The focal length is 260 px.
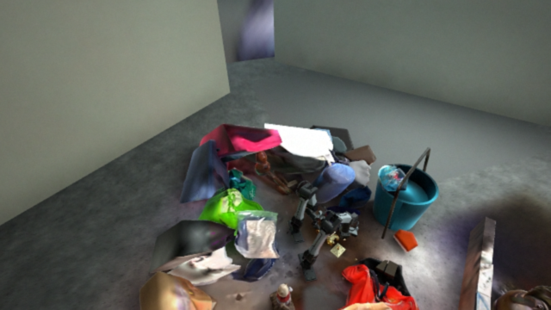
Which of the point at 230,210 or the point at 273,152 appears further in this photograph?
the point at 273,152

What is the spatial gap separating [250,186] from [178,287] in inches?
39.70

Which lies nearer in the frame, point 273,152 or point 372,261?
point 372,261

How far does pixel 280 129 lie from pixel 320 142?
1.338 feet

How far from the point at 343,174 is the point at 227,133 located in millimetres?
1057

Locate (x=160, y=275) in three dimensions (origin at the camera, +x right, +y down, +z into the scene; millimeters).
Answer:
(-742, 775, 1671)

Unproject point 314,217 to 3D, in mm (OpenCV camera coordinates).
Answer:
(317, 506, 2099)

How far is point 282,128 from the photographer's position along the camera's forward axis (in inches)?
96.09

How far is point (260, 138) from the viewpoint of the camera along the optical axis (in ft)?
7.277

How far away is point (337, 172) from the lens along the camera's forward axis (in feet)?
7.041

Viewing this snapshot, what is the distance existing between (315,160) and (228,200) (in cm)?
80.0

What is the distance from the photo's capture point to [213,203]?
6.591ft

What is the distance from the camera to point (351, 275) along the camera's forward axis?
1.543 m

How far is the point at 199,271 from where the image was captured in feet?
5.725

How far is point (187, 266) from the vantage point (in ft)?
5.708

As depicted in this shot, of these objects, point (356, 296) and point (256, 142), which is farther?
point (256, 142)

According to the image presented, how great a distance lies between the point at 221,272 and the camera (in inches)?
68.60

